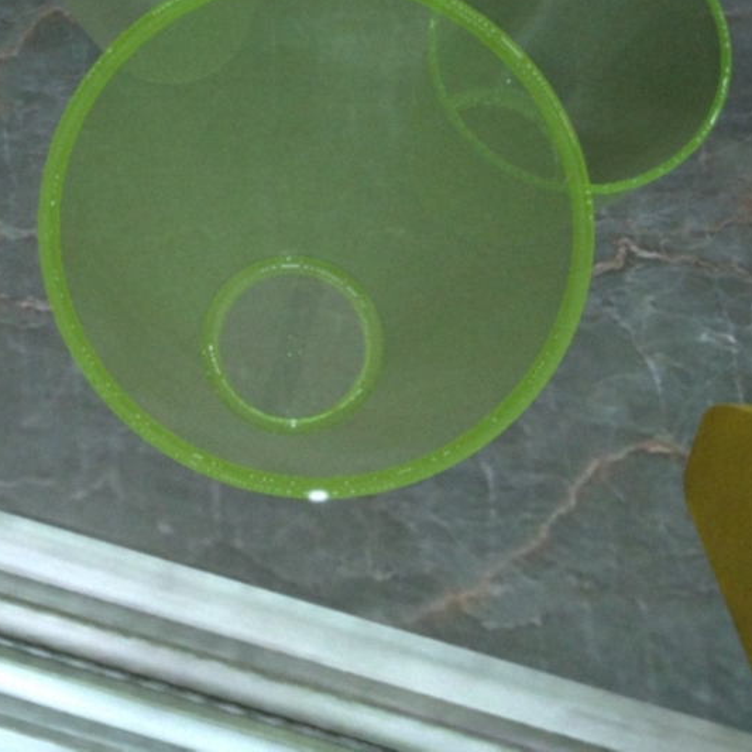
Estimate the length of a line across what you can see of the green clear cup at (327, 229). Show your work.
Actual span: about 8.4 cm
Opposite edges: (38, 229), (593, 229)
Span in pixels = 593 - 38 = 555 px
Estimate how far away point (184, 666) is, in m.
0.26
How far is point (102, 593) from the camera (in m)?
0.26
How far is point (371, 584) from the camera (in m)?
0.24
